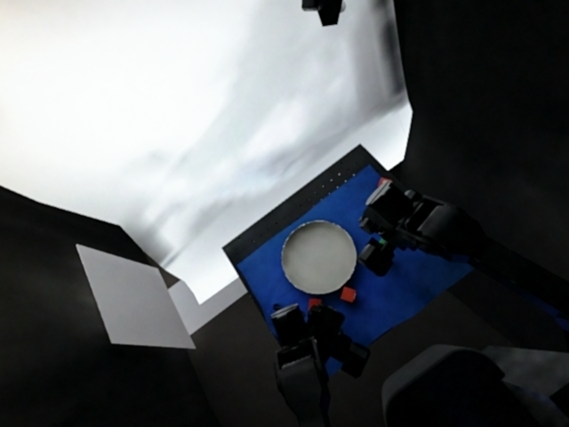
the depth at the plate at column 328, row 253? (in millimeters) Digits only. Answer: 887
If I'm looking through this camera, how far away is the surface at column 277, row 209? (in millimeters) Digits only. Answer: 975
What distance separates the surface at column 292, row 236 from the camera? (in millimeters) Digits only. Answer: 911
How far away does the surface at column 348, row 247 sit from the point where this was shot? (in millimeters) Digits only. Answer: 876
